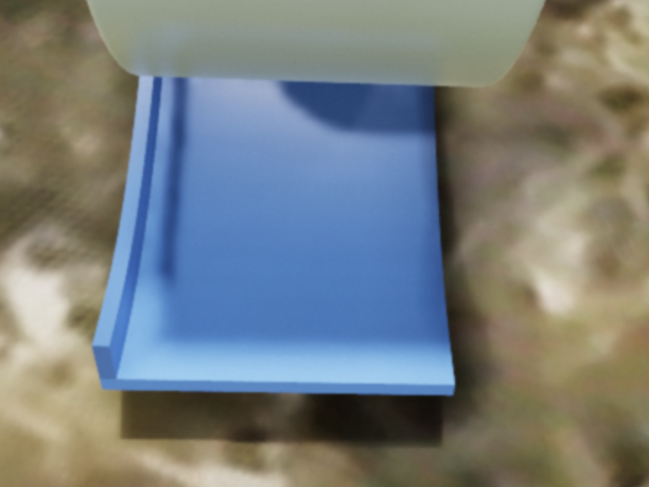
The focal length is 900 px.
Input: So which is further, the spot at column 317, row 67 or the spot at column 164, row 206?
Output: The spot at column 164, row 206
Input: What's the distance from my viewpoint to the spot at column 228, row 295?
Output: 0.146 meters
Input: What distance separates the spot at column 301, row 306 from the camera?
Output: 0.145 meters
